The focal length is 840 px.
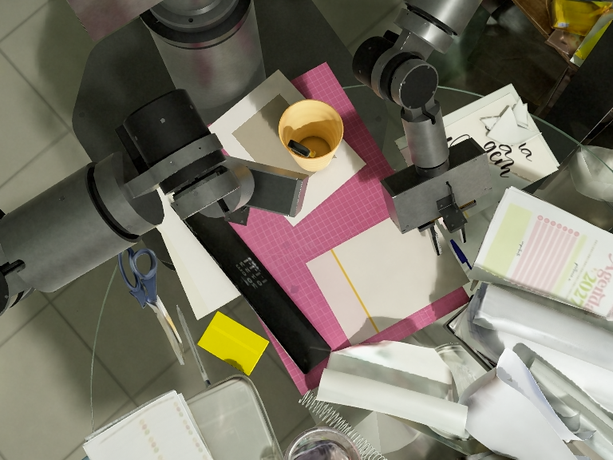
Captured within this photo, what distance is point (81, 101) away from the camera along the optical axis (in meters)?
1.750

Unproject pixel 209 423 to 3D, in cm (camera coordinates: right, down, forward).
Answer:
(-14.2, 28.4, 123.5)

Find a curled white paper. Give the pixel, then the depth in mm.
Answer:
[381,374], 1276 mm

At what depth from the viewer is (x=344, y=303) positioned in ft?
4.272

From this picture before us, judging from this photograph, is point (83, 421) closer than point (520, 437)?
No

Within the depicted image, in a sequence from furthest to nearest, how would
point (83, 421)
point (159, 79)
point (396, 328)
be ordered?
point (83, 421) > point (159, 79) > point (396, 328)

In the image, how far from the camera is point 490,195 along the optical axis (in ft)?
4.375

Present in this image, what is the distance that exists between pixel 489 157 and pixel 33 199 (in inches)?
30.95

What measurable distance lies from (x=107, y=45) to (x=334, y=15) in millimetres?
668

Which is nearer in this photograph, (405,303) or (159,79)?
(405,303)

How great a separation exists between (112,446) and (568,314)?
0.686 metres

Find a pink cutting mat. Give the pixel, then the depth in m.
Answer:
(266, 238), 1.326 m

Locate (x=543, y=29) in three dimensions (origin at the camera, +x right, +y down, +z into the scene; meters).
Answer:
(0.401, -0.339, 1.429)

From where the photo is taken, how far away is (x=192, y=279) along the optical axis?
1.315 meters

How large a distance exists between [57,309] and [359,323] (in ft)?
3.355

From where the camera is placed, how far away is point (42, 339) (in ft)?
6.685

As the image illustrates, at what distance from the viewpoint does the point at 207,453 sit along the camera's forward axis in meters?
1.221

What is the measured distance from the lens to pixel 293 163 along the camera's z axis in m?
1.348

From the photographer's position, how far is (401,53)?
3.502 ft
